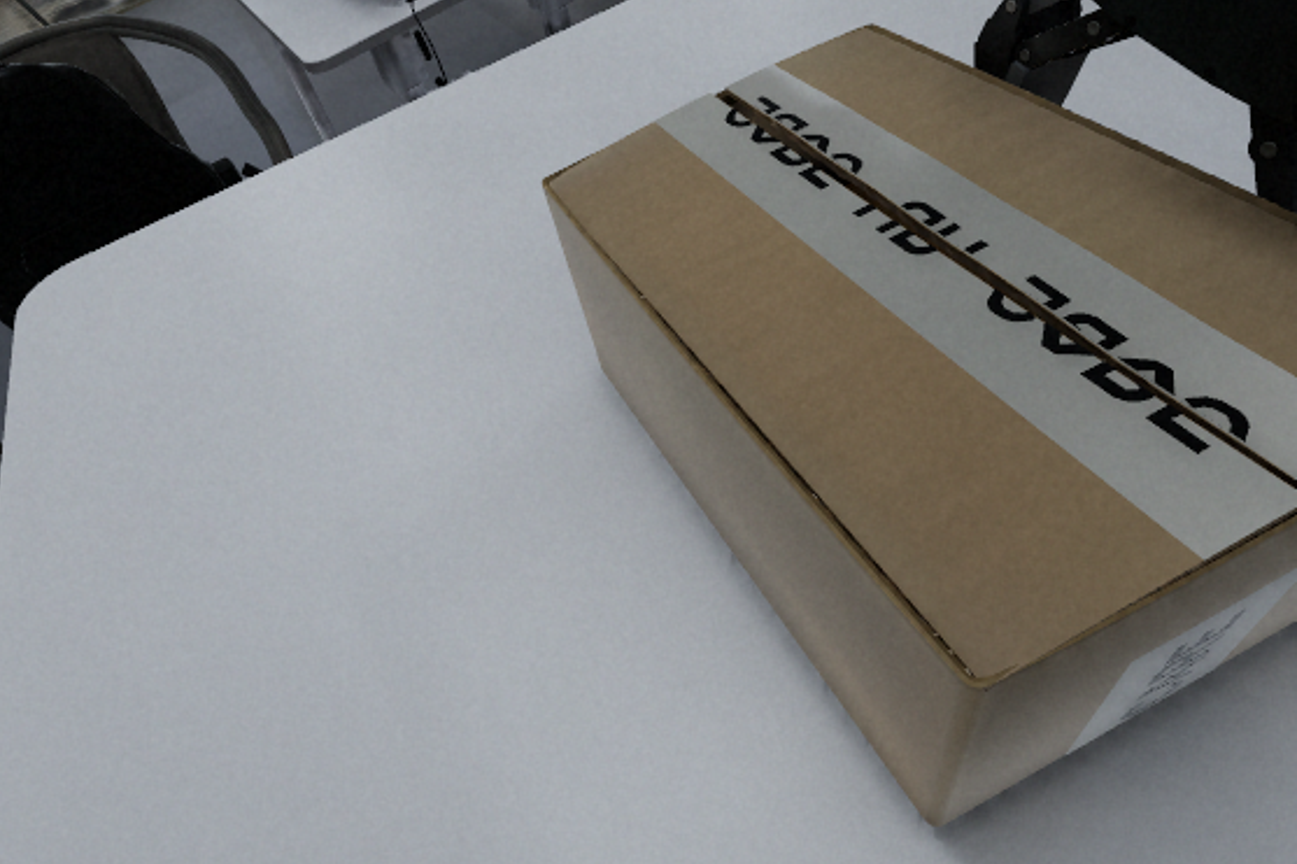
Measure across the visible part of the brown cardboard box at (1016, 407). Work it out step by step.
Real size ≈ 22.6 cm
Edge pixels: (808, 48), (1179, 688)
Size in pixels = √((1179 - 808)² + (688 - 48)²) = 740 px
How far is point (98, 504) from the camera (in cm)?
40.1
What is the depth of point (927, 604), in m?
0.159
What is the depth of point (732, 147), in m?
0.274
